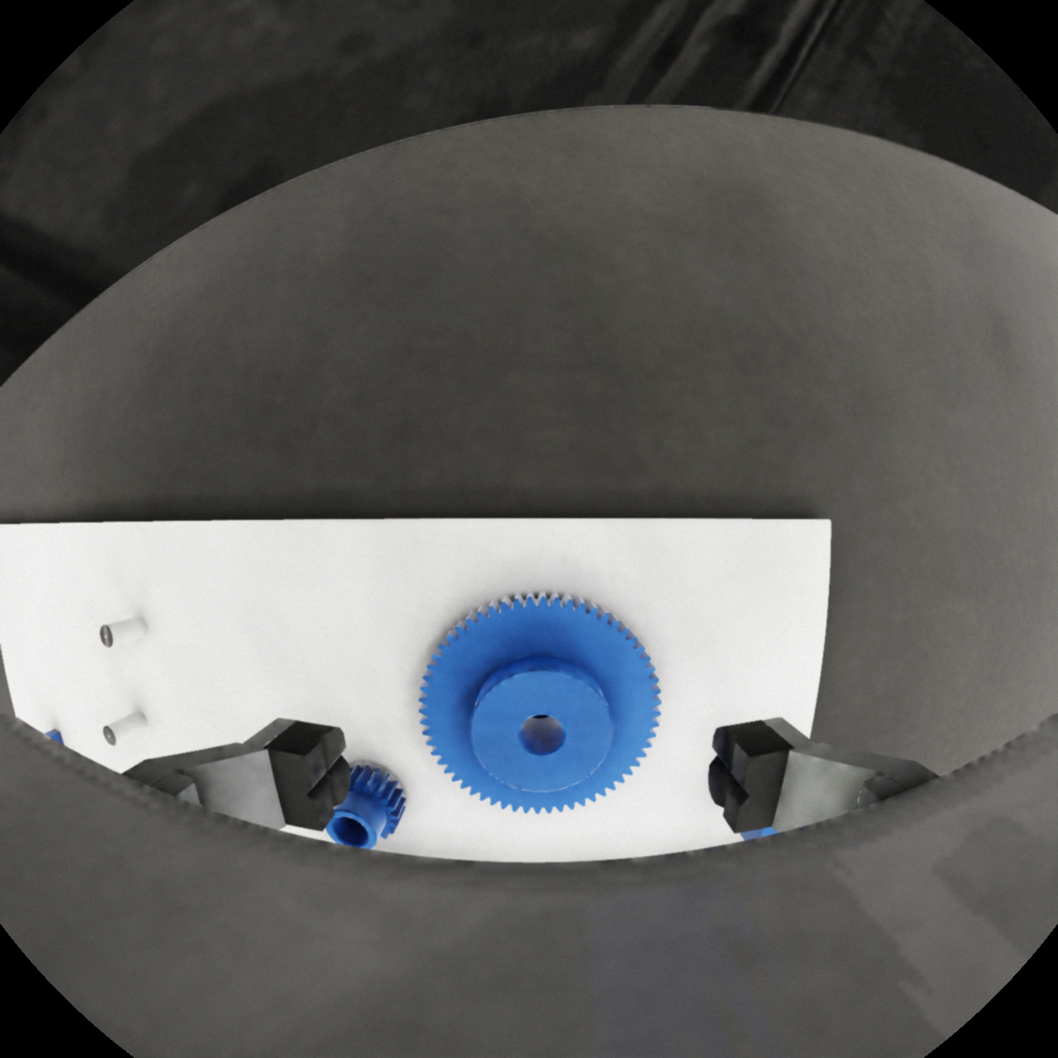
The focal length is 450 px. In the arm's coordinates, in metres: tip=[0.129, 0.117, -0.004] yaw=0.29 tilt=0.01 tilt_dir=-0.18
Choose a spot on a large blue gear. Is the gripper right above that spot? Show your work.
Large blue gear: at (497, 684)
Going straight down, the gripper lands at: (528, 705)
Offset right in the image: about -0.006 m
Offset up in the image: about 0.013 m
Image right, in the arm's axes = (cos(yaw), sin(yaw)) = (cos(0.29), sin(0.29)) = (0.958, 0.286)
Image up, in the arm's axes = (-sin(yaw), cos(yaw)) = (-0.286, 0.958)
Move = offset right * image right + offset up * image up = -0.006 * (0.958, 0.286) + 0.013 * (-0.286, 0.958) = (-0.009, 0.011) m
Target = tip + move = (0.129, 0.117) + (-0.009, 0.011) = (0.120, 0.128) m
Distance to move = sqrt((-0.009)^2 + 0.011^2) = 0.014 m
Lined up (within 0.02 m)? 0.014 < 0.02, so yes
